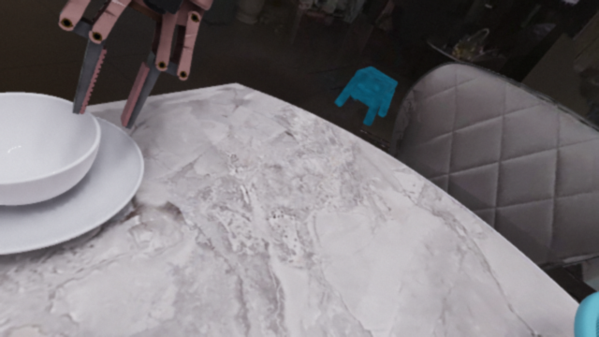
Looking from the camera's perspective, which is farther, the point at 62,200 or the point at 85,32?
the point at 62,200

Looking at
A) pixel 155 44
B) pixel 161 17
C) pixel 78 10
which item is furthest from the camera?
pixel 155 44

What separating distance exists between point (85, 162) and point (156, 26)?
0.422 ft

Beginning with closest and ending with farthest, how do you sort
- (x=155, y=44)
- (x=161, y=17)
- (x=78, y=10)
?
(x=78, y=10)
(x=161, y=17)
(x=155, y=44)

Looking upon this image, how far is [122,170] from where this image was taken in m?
0.315

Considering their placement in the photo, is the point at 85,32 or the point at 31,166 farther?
the point at 31,166

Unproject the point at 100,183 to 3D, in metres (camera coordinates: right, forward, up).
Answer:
(-0.194, 0.304, -0.014)

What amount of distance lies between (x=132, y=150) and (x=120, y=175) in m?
0.031

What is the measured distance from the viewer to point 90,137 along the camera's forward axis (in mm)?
293

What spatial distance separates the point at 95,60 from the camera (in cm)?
23.9

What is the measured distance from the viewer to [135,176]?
305 mm

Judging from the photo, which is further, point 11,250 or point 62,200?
point 62,200

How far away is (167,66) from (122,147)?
118 mm

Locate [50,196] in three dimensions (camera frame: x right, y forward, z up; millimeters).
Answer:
(-202, 252, -22)

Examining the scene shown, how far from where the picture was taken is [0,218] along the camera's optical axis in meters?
0.251

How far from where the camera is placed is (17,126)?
28.9 centimetres

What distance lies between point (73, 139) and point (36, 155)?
0.112 feet

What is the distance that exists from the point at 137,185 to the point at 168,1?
16.5cm

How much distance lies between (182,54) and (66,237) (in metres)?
0.169

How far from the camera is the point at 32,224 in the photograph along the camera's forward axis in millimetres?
255

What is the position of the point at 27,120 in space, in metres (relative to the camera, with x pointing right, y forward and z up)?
(-0.254, 0.291, 0.045)

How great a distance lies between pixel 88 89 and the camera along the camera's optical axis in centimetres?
24.7

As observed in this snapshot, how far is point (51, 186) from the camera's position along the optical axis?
24.1 cm
